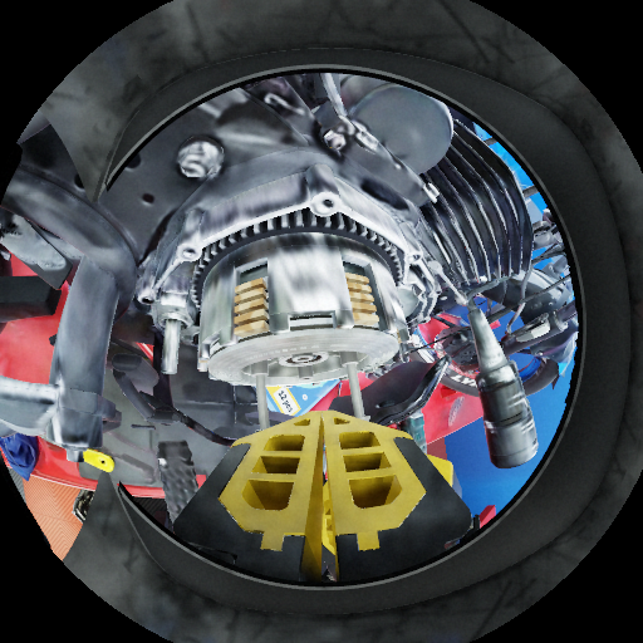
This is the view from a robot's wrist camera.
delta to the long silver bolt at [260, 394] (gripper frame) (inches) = left 1.3 / down 0.5 / forward 1.2
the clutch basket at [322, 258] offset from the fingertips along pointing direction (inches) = 1.1
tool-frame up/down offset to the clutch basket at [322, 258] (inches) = up 2.4
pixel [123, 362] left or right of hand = left
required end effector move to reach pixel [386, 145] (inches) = right 1.3 / up 4.7 / forward 2.4
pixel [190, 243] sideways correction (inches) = left 2.3
